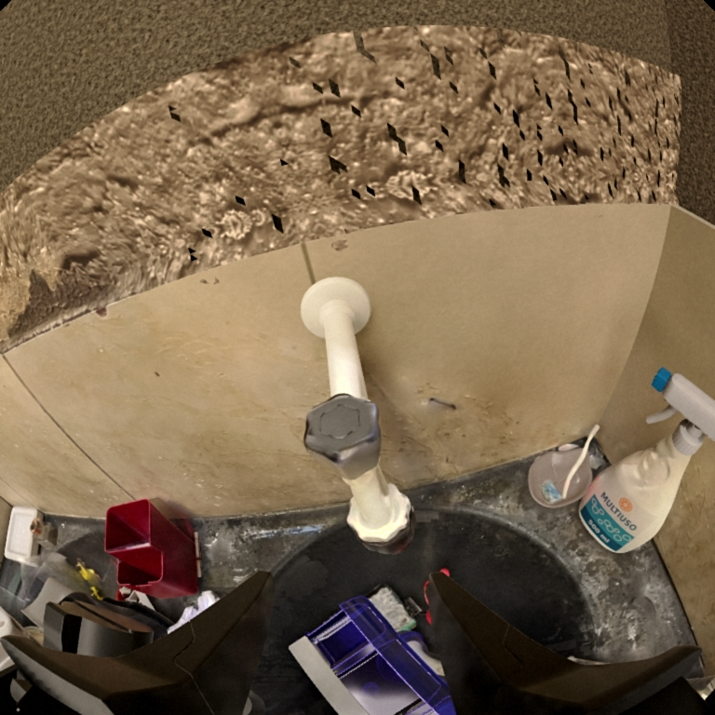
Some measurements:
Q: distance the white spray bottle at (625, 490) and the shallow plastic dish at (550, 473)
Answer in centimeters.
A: 14.1 centimetres
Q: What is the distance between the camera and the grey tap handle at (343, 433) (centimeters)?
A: 12.1 centimetres
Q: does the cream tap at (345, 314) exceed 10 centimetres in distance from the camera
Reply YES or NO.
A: YES
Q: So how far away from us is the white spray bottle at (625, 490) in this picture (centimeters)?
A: 26.9 centimetres
